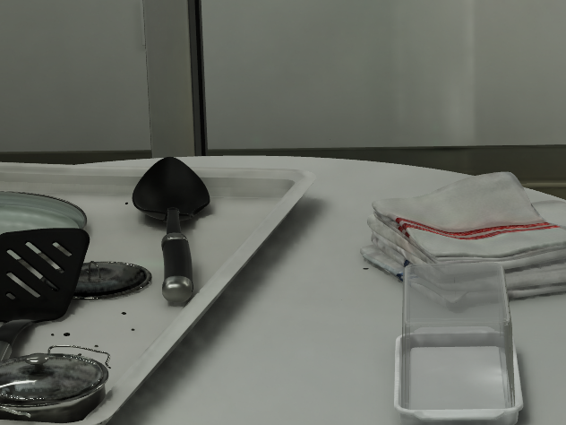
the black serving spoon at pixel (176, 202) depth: 6 feet.
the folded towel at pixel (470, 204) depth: 6 feet.
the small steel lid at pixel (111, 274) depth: 6 feet.
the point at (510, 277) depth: 5 feet.
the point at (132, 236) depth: 6 feet.
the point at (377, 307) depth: 5 feet.
